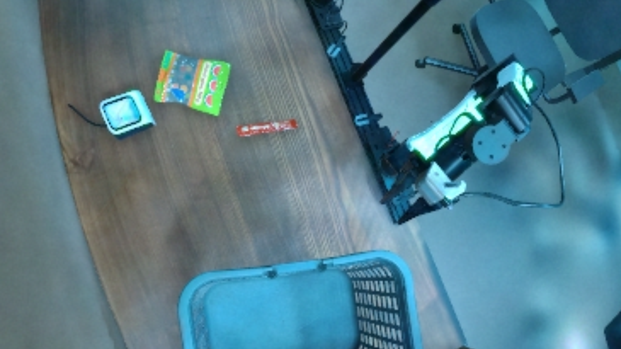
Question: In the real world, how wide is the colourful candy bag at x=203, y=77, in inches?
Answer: 4.5

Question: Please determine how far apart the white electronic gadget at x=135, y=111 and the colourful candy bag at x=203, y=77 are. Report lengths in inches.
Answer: 7.4

